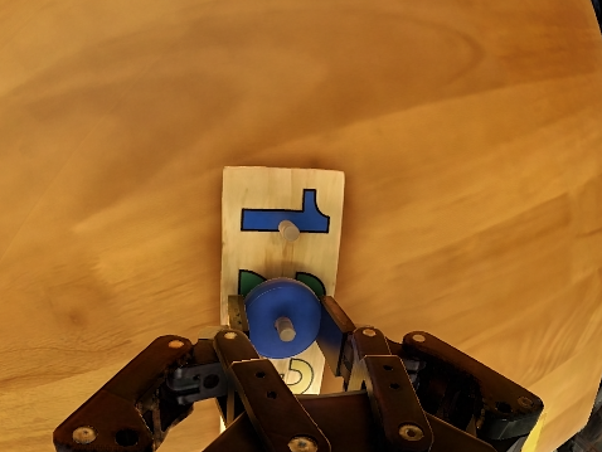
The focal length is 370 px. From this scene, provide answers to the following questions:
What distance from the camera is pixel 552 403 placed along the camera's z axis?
0.27 metres

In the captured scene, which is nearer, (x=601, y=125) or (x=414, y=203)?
(x=414, y=203)

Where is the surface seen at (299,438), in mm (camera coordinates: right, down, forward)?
(1, 44, 67)

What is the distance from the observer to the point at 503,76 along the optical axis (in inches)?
7.30

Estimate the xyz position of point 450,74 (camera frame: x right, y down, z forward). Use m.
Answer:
(0.083, -0.082, 0.177)

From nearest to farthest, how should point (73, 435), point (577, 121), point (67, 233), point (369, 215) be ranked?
point (73, 435) → point (67, 233) → point (369, 215) → point (577, 121)

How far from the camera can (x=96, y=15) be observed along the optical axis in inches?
5.18

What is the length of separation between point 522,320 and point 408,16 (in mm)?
207

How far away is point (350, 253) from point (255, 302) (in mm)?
57

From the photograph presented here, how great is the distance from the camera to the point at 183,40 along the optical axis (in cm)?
14.5

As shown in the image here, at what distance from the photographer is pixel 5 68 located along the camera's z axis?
0.12 meters

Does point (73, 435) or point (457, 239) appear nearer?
point (73, 435)

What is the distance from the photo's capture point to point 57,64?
13.2 cm

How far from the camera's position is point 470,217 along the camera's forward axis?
19.7 cm

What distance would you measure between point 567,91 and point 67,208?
1.029ft

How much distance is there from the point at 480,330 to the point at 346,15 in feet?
0.66

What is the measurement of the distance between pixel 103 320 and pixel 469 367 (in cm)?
16.5

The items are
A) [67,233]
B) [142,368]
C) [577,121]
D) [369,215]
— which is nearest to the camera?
[142,368]

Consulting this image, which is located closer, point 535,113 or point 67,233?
point 67,233

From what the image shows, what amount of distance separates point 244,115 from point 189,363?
107mm

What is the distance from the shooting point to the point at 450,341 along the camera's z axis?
212mm

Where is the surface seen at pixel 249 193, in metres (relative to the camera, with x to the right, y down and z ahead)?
(-0.021, -0.014, 0.153)

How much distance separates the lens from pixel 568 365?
260 mm
